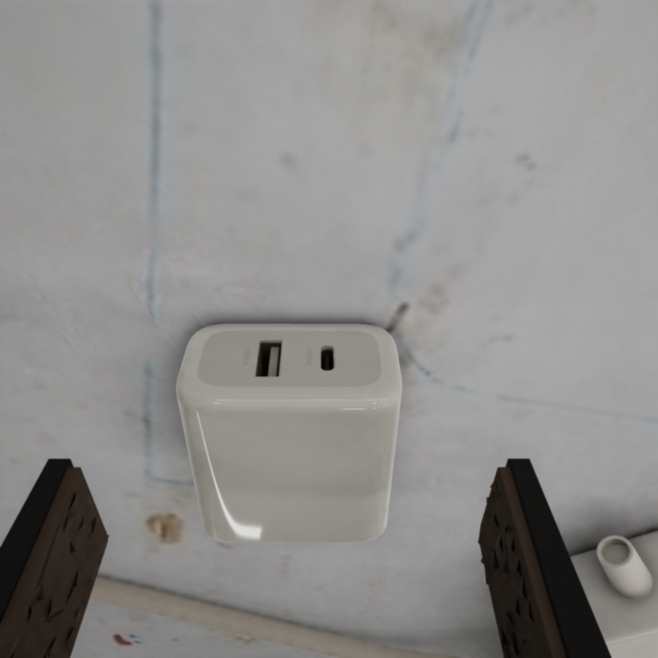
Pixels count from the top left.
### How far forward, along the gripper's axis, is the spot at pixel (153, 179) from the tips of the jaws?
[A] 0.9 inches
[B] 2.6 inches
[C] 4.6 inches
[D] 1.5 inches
D

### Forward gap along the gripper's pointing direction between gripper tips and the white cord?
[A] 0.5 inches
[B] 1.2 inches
B

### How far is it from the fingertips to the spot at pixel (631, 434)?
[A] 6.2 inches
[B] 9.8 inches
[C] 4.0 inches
C

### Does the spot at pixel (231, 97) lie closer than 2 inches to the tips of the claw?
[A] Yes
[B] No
B

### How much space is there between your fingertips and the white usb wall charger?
0.5 inches

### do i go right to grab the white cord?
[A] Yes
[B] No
B

